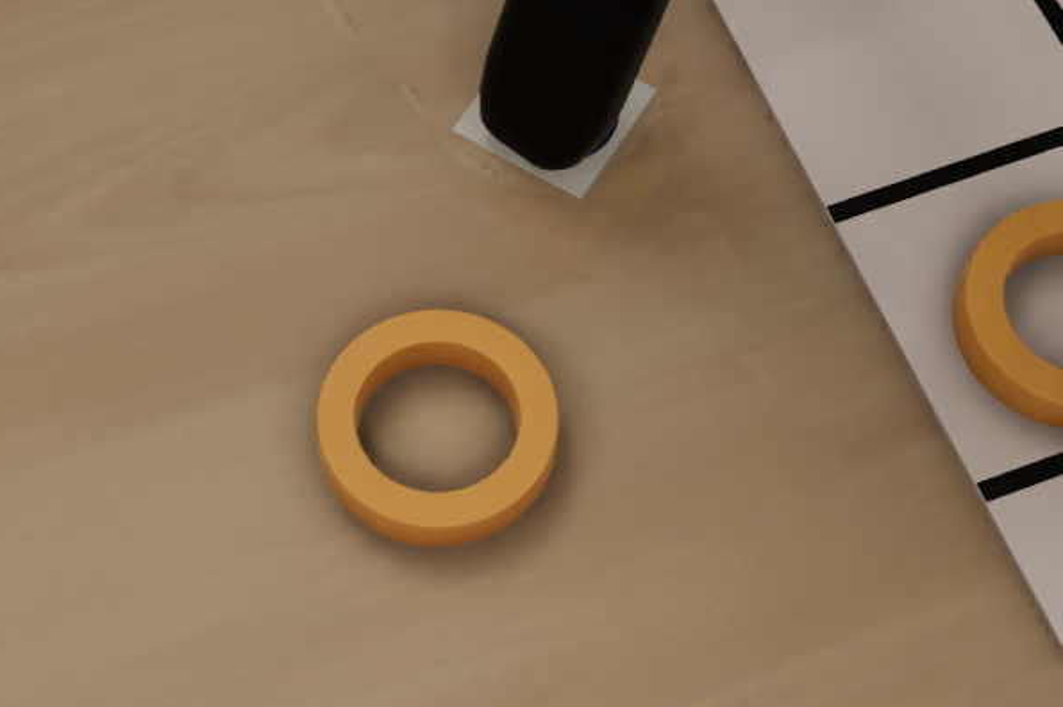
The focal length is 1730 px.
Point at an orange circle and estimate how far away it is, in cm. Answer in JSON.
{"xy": [458, 509], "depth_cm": 29.0}
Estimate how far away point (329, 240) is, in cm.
32.0
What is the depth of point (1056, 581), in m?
0.290
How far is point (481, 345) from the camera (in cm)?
30.1
